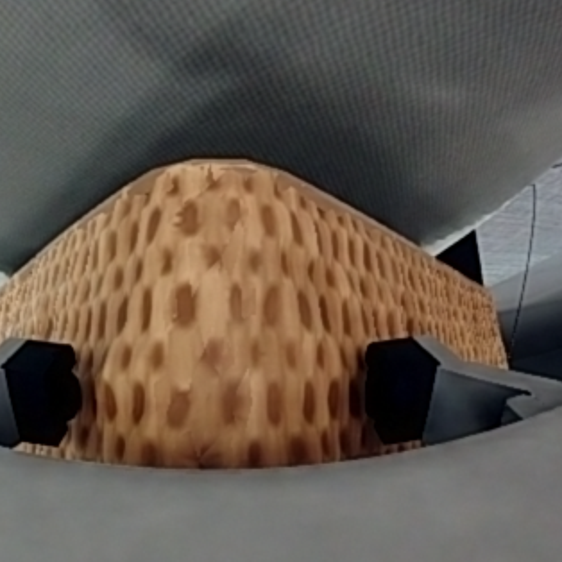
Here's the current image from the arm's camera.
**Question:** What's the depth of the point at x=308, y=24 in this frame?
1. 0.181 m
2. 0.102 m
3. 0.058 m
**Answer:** 2. 0.102 m

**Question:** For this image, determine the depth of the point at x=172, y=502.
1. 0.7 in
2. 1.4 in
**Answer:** 2. 1.4 in

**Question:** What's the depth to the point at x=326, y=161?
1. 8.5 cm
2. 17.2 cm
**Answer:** 2. 17.2 cm

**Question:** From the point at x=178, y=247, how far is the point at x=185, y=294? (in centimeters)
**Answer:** 1.0 cm

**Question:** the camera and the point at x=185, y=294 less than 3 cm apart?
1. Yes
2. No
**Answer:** 2. No

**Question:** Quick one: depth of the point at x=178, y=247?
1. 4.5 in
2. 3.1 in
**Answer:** 2. 3.1 in

